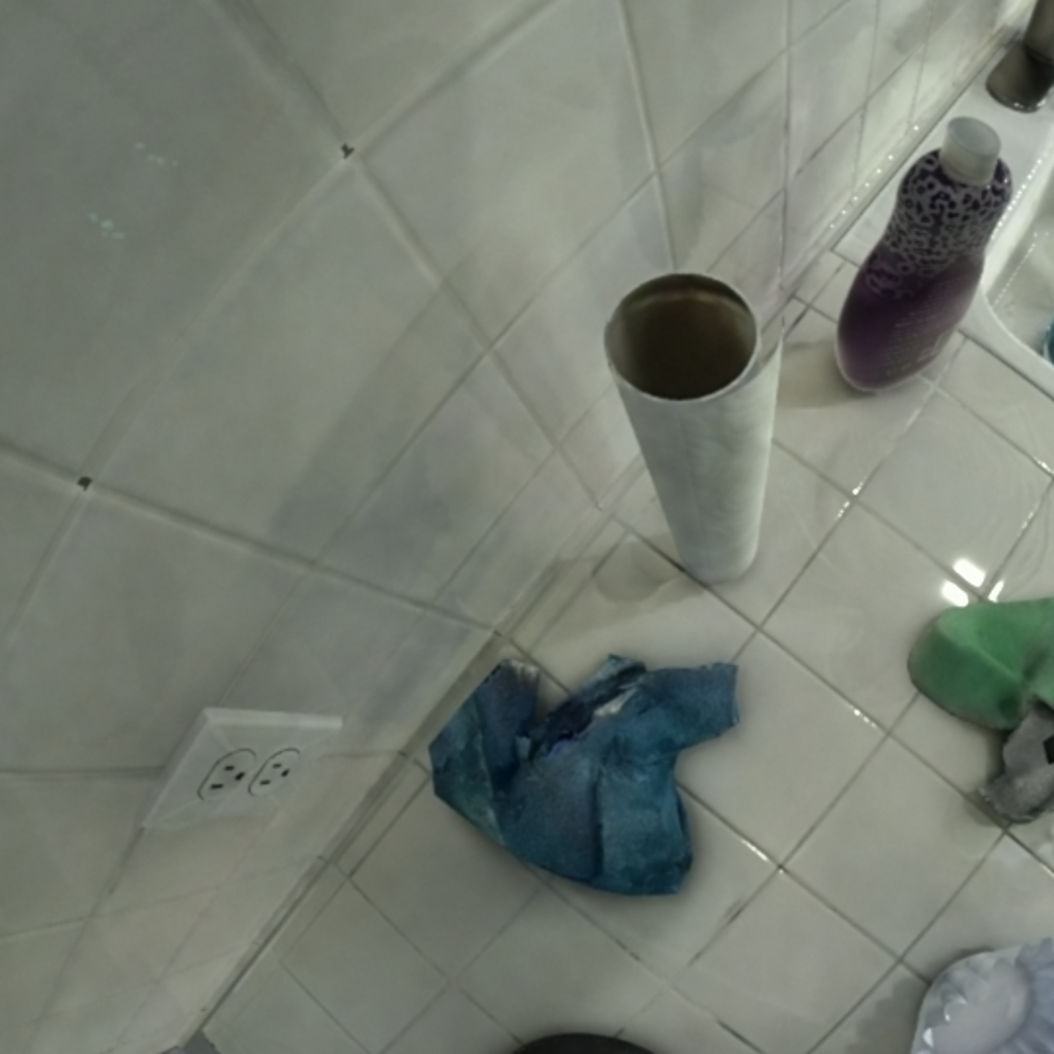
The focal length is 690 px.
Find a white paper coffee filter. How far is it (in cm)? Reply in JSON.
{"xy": [955, 1037], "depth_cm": 36.1}
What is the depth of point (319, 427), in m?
0.21
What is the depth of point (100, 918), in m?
0.27
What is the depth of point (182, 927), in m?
0.35
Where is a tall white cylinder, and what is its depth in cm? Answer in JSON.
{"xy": [701, 423], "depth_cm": 19.6}
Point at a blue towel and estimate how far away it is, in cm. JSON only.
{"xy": [630, 810], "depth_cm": 40.0}
